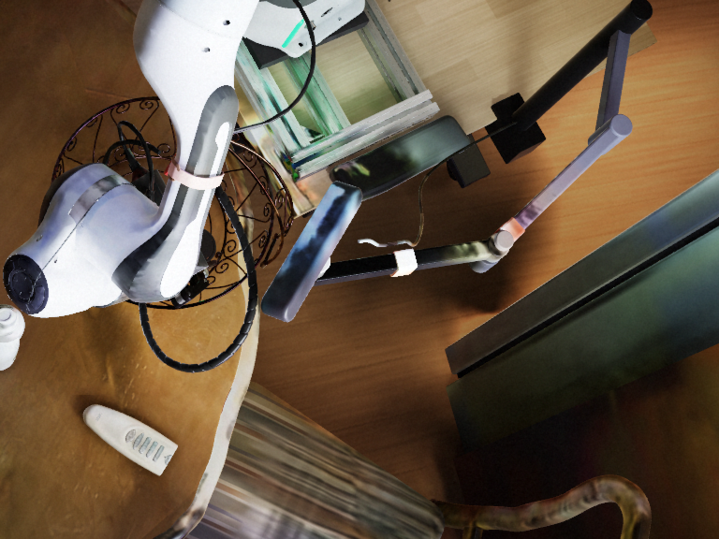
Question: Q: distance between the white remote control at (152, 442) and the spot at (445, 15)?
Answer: 0.86 metres

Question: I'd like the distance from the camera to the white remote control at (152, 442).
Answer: 1.89 metres

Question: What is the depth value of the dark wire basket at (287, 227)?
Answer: 1.83 metres

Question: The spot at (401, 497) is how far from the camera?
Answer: 2.31 metres

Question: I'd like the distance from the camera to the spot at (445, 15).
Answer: 2.28 metres

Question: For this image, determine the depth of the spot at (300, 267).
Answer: 1.51 metres

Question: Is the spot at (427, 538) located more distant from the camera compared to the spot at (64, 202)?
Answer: yes

